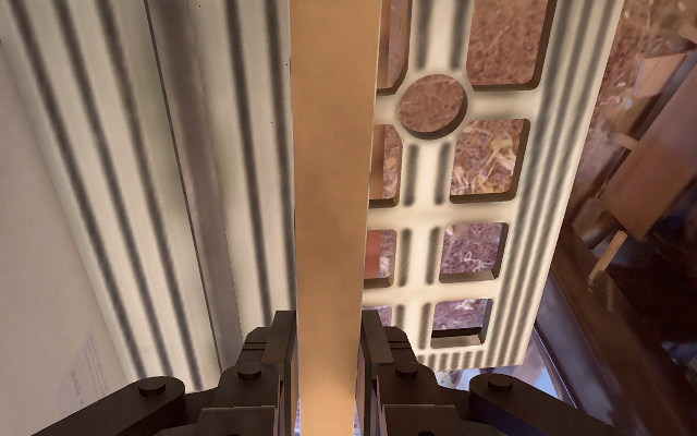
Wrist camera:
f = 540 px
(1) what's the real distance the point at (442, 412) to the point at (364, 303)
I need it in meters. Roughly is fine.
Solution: ~0.24 m
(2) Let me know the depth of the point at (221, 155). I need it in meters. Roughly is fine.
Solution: 0.26 m.
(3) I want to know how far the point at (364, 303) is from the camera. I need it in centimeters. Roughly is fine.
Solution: Approximately 32 cm.
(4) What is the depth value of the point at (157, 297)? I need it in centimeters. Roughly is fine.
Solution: Estimated at 30 cm.
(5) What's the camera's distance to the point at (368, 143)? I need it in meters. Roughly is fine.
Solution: Its depth is about 0.10 m.
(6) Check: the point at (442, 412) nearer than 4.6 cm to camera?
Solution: Nope.
